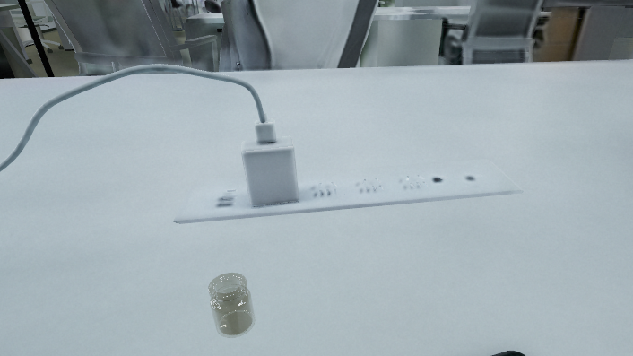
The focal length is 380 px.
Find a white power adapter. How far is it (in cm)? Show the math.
Pixel: (281, 186)
Endpoints: (267, 142), (273, 204)
Apparent size = sqrt((273 - 267)^2 + (204 - 142)^2) = 62 px
Real size ≈ 5.2 cm
Distance from the camera = focal length * real size / apparent size = 380 * 5.2 / 62 = 31.9 cm
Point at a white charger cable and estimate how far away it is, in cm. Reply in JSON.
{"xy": [269, 131], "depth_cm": 30.0}
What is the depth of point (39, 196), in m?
0.341
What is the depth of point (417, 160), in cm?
41.3
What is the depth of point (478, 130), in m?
0.500
